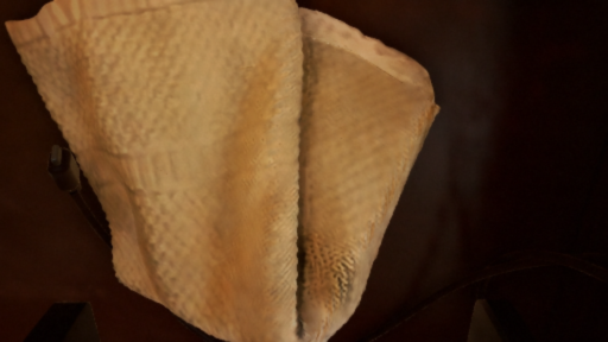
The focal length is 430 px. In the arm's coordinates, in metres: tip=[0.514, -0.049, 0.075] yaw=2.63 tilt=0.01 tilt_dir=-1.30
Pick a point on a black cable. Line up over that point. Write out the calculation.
Black cable: at (504, 264)
Where the gripper would land: (293, 192)
Error right in the picture: about 0.091 m
Error up in the picture: about -0.040 m
Picture right, in the arm's axes = (cos(yaw), sin(yaw)) = (cos(2.63), sin(2.63)) = (-0.872, 0.490)
Picture up, in the arm's axes = (-sin(yaw), cos(yaw)) = (-0.490, -0.872)
Move = error right * picture right + error up * picture up = 0.091 * (-0.872, 0.490) + (-0.040) * (-0.490, -0.872) = (-0.060, 0.079) m
Target = tip + move = (0.514, -0.049) + (-0.060, 0.079) = (0.454, 0.030) m
Length of the move = sqrt((-0.060)^2 + 0.079^2) = 0.099 m
Already lined up (within 0.02 m)? 0.099 >= 0.02, so no
